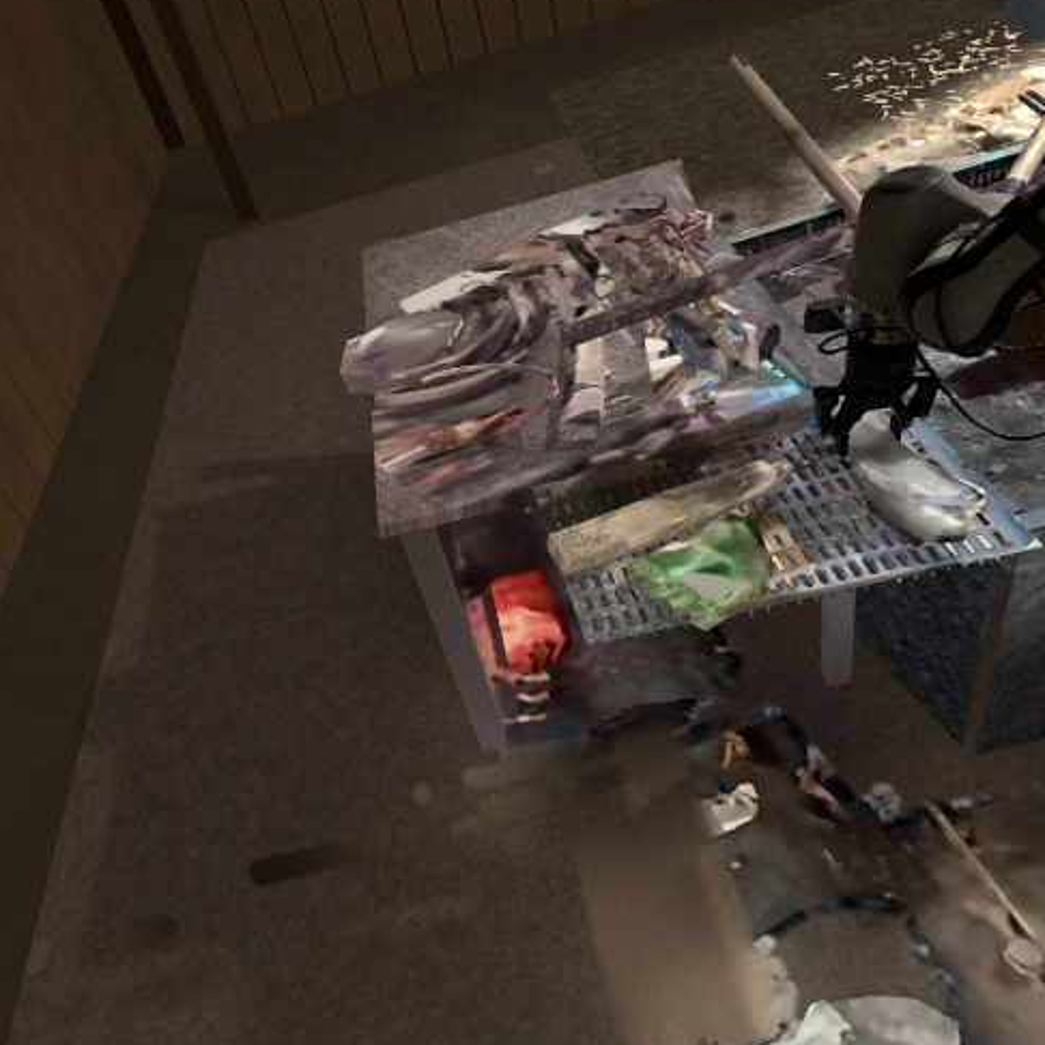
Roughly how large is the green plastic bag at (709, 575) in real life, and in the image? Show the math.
True span ≈ 14.1 cm
Edges: (663, 599), (767, 547)
Apparent span = sqrt((767 - 663)^2 + (599 - 547)^2) = 116 px
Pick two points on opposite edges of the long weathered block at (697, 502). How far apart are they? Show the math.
True span ≈ 33.8 cm
Edges: (553, 558), (793, 466)
Apparent span = sqrt((793 - 553)^2 + (558 - 466)^2) = 257 px
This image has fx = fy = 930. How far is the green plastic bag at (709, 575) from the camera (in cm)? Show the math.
Distance = focal length * true span / apparent span = 930 * 14.1 / 116 = 113.0 cm
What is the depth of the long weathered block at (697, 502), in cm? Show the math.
Distance = focal length * true span / apparent span = 930 * 33.8 / 257 = 122.3 cm
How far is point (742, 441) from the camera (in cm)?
130.7
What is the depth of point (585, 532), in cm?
119.1
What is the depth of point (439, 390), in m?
1.581
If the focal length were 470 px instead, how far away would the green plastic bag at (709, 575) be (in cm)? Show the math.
Distance = focal length * true span / apparent span = 470 * 14.1 / 116 = 57.1 cm
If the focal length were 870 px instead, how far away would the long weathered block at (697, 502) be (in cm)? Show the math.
Distance = focal length * true span / apparent span = 870 * 33.8 / 257 = 114.4 cm
